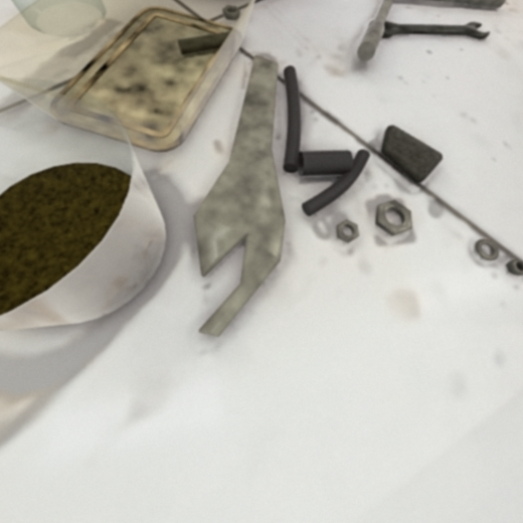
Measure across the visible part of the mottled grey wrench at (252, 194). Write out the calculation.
True span ≈ 4.3 cm
Edge pixels: (205, 197), (280, 193)
Span in the image = √((280 - 205)² + (197 - 193)²) = 75 px
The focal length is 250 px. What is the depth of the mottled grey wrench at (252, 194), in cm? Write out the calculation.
Depth = focal length × true span / span in the image = 250 × 4.3 / 75 = 14.3 cm
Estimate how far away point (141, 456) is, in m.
0.10
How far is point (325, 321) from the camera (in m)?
0.13
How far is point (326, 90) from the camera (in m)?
0.20
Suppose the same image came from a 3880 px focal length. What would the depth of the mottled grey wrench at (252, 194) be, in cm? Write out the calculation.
Depth = focal length × true span / span in the image = 3880 × 4.3 / 75 = 222.5 cm
